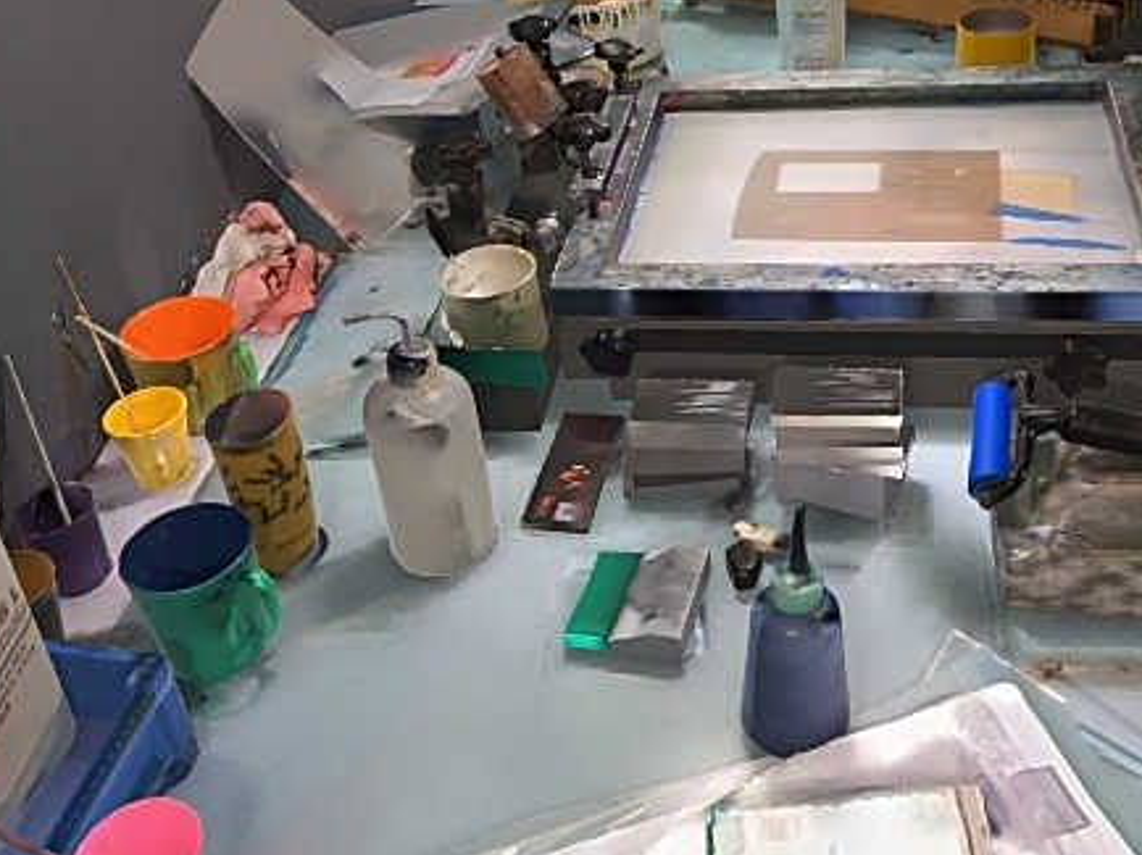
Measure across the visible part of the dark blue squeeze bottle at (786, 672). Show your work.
Physical size ≈ 6.0 cm
Edge pixels: (744, 672), (847, 672)
Apparent size = 847 - 744 = 103 px
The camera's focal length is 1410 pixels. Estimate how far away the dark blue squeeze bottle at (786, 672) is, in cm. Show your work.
Distance from the camera = focal length * physical size / apparent size = 1410 * 6.0 / 103 = 82.1 cm
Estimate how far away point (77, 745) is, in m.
0.895
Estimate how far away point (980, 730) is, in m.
0.832
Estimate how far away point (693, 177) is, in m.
1.297
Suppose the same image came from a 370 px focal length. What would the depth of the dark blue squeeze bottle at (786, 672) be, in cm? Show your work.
Distance from the camera = focal length * physical size / apparent size = 370 * 6.0 / 103 = 21.6 cm
